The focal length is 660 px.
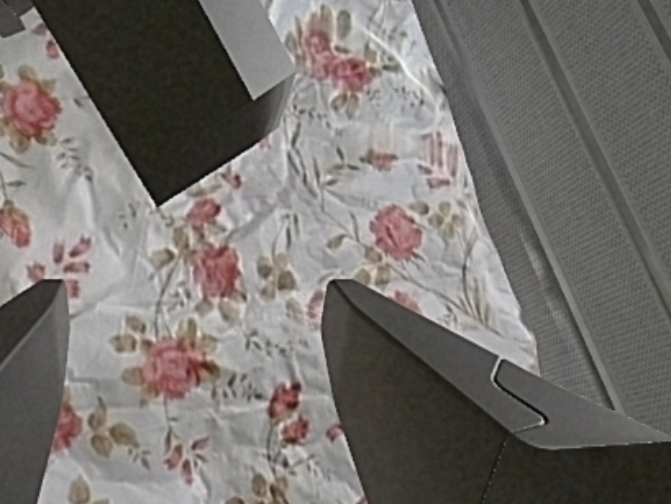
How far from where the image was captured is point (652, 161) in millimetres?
1503

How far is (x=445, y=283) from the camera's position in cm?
80.9

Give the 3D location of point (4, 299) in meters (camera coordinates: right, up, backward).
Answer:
(-0.291, -0.041, -0.528)

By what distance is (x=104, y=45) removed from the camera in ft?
0.277

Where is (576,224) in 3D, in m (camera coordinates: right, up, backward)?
(0.474, 0.039, -1.640)

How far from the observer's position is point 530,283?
1748 mm

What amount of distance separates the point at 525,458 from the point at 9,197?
0.596 metres

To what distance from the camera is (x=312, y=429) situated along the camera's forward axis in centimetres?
64.5

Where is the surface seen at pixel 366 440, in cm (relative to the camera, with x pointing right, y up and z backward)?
(0.3, -2.7, -9.6)

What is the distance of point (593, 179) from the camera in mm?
1601

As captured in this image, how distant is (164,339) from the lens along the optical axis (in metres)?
0.588

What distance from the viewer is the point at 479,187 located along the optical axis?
1.841 m

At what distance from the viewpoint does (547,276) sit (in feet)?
5.614

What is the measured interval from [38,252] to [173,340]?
148 millimetres

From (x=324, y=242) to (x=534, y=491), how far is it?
2.203 feet
